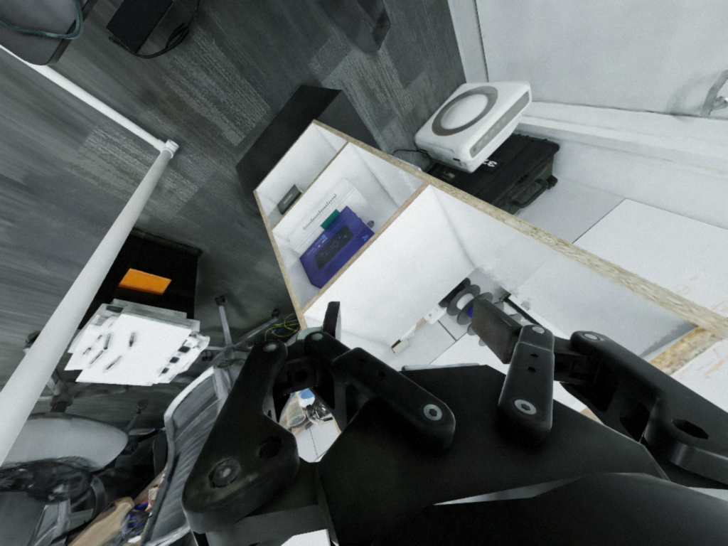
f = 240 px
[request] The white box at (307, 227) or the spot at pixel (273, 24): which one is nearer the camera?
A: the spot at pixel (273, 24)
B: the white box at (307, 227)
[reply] B
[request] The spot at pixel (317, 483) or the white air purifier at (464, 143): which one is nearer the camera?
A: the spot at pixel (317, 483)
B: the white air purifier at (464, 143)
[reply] A
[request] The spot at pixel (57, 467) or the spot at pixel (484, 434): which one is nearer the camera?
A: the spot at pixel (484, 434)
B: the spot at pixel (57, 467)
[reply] A
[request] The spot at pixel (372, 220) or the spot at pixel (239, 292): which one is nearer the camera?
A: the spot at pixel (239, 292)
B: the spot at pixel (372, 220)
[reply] B
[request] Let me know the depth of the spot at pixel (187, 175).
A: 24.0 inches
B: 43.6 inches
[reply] B
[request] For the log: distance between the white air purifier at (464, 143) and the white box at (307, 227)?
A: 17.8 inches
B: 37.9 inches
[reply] B
